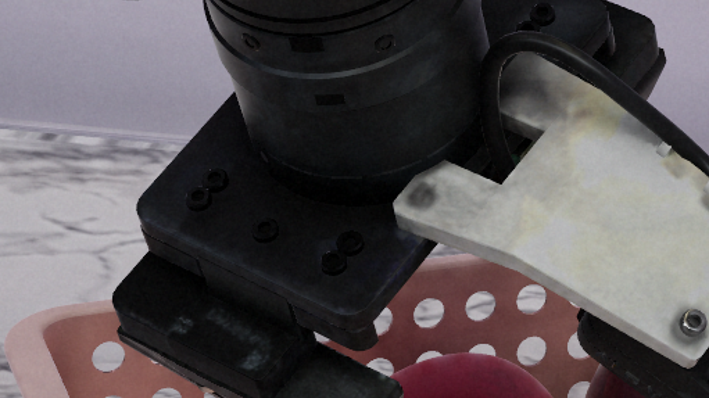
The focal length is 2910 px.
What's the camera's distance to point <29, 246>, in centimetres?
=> About 101.4 cm.
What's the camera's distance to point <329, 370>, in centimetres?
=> About 64.6 cm.
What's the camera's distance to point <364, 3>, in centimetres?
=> About 59.0 cm.
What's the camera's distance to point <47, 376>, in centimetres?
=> About 73.1 cm.
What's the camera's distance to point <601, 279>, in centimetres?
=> About 61.5 cm.
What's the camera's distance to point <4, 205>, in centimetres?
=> About 104.6 cm.
